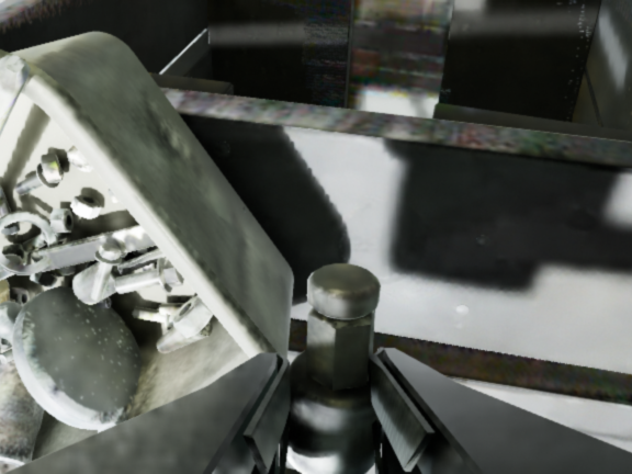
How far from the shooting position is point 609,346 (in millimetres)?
227

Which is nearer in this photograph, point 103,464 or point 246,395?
point 103,464

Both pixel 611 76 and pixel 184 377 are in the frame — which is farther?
pixel 611 76

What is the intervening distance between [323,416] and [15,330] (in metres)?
0.14

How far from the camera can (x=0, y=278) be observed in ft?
0.79

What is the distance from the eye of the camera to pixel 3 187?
0.24 meters

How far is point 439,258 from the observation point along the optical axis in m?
0.22

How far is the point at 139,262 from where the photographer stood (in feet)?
0.75

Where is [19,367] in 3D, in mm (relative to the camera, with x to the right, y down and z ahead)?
(-94, 41, 219)

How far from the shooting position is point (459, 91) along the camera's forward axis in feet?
1.61

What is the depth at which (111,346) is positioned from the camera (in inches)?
9.84

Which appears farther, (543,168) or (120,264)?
(120,264)

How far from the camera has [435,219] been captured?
0.21 meters

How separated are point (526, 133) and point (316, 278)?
112mm

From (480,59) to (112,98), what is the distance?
1.169 feet

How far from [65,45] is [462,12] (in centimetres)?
34.4

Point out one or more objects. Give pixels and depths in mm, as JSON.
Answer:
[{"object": "thick grey disc", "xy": [74, 335], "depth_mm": 238}]

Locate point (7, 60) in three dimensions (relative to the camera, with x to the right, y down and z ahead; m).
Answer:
(-0.060, -0.034, 0.135)
